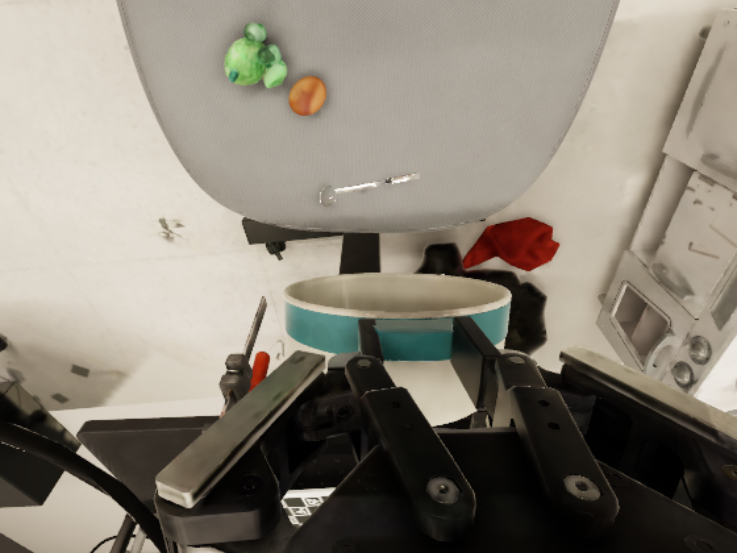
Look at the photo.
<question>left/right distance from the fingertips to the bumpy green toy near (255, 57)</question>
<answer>Roughly 110 millimeters to the left.</answer>
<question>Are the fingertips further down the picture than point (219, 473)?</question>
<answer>No.</answer>
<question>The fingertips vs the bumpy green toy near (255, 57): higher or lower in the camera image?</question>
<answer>In the camera image, the fingertips appear lower than the bumpy green toy near (255, 57).</answer>
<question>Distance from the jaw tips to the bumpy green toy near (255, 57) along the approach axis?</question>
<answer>I'd say 296 millimeters.</answer>
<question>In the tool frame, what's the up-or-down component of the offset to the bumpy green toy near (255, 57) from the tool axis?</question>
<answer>Approximately 158 millimeters up.</answer>
